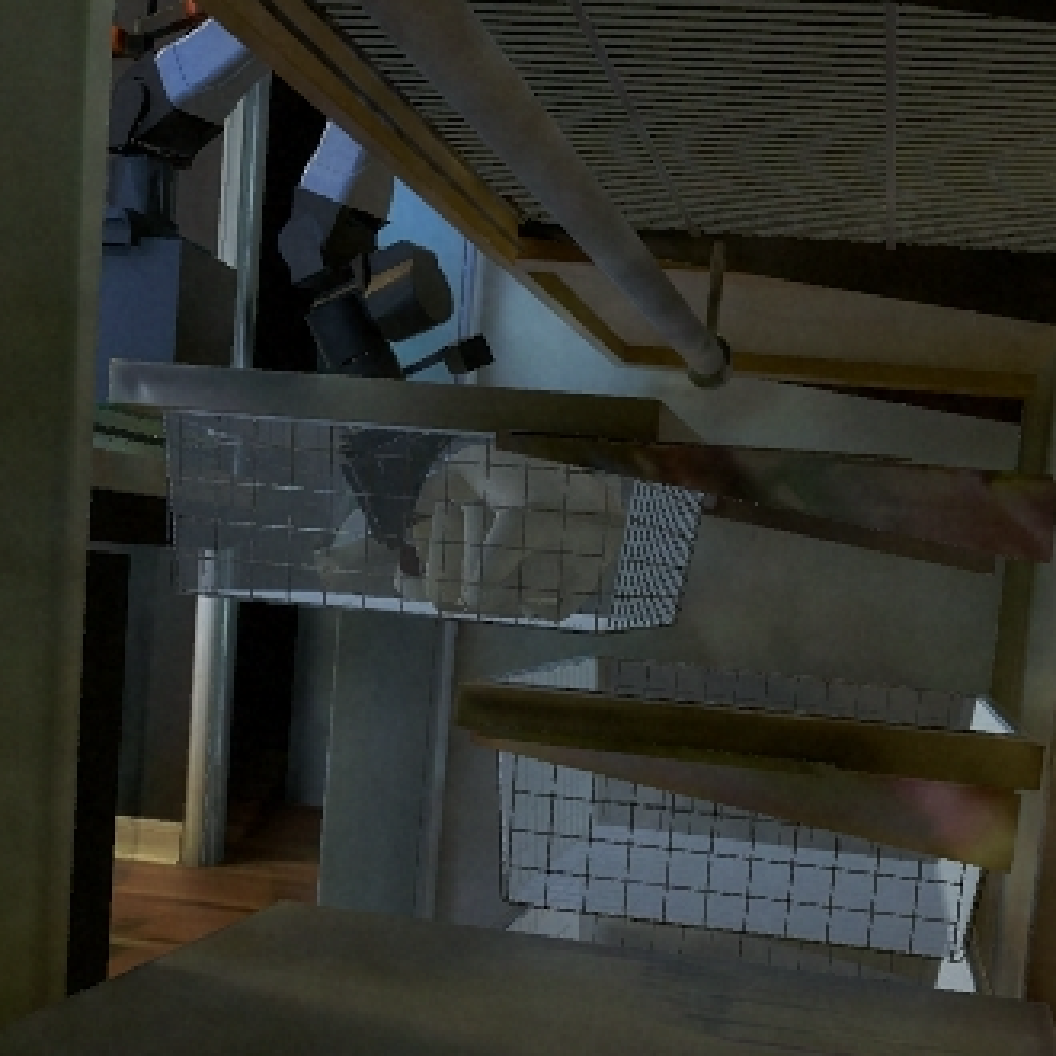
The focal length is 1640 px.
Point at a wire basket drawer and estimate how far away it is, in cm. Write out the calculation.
Location: (305, 452)
Endpoints: (399, 613), (416, 380)
Apparent span = sqrt((416 - 399)^2 + (613 - 380)^2) = 234 px
True span: about 19.0 cm
Depth = focal length * true span / apparent span = 1640 * 19.0 / 234 = 133.2 cm
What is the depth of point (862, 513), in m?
1.184
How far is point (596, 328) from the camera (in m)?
1.583
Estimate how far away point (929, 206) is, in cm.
103.8
